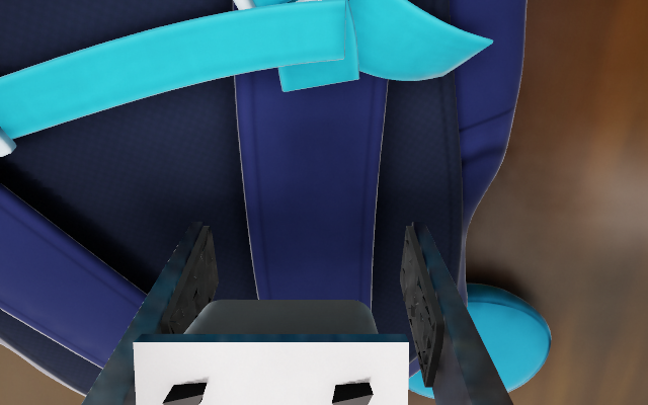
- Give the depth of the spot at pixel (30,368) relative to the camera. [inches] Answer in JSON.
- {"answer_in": 11.3}
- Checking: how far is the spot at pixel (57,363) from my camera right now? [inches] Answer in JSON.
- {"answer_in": 8.2}
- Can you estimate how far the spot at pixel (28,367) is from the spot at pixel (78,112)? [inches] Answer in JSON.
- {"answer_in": 9.8}
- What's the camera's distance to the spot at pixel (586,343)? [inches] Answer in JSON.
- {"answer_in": 10.9}
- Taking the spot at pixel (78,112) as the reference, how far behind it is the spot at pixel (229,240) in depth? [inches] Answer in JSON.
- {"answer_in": 2.2}
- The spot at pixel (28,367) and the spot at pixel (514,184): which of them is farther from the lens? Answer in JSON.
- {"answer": "spot at pixel (28,367)"}
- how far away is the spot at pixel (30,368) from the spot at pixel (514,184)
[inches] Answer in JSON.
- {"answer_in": 12.7}
